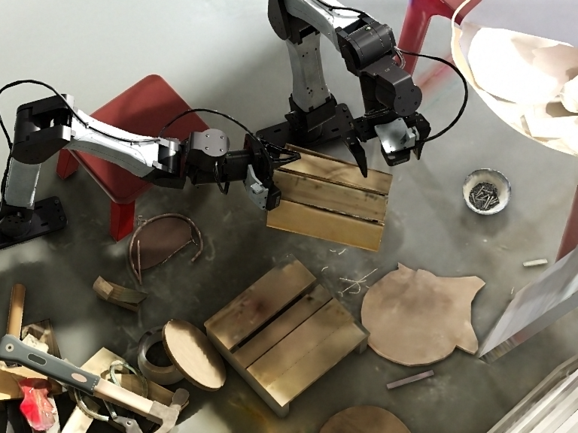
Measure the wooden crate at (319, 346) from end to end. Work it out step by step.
Real span: about 22.8 cm
Opposite edges: (239, 373), (332, 296)
Span in pixels = sqrt((332 - 239)^2 + (373 - 296)^2) = 121 px
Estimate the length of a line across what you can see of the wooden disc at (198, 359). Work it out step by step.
Real span: about 15.6 cm
Opposite edges: (164, 325), (223, 384)
Span in pixels = sqrt((223 - 164)^2 + (384 - 325)^2) = 83 px
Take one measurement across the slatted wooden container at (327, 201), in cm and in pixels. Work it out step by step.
Real span: about 15.4 cm
Opposite edges: (319, 238), (338, 158)
Span in pixels = sqrt((338 - 319)^2 + (238 - 158)^2) = 82 px
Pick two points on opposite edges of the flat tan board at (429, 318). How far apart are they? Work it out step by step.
Real span: about 21.0 cm
Opposite edges: (362, 307), (471, 326)
Span in pixels = sqrt((471 - 362)^2 + (326 - 307)^2) = 111 px
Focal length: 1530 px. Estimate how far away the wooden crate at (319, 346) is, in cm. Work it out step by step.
Distance = focal length * real span / span in pixels = 1530 * 22.8 / 121 = 288.3 cm
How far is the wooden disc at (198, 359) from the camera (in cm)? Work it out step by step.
Distance = focal length * real span / span in pixels = 1530 * 15.6 / 83 = 287.6 cm
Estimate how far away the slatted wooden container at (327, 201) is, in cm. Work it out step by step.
Distance = focal length * real span / span in pixels = 1530 * 15.4 / 82 = 287.3 cm
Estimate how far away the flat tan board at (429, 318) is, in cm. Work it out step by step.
Distance = focal length * real span / span in pixels = 1530 * 21.0 / 111 = 289.5 cm
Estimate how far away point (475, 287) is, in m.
2.947
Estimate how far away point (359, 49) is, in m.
2.565
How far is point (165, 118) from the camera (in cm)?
301.3
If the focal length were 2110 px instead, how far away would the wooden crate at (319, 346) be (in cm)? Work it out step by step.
Distance = focal length * real span / span in pixels = 2110 * 22.8 / 121 = 397.6 cm
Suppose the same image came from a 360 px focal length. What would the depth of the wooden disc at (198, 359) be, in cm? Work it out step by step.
Distance = focal length * real span / span in pixels = 360 * 15.6 / 83 = 67.7 cm
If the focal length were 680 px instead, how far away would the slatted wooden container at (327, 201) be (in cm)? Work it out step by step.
Distance = focal length * real span / span in pixels = 680 * 15.4 / 82 = 127.7 cm
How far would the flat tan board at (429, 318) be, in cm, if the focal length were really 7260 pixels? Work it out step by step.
Distance = focal length * real span / span in pixels = 7260 * 21.0 / 111 = 1373.5 cm
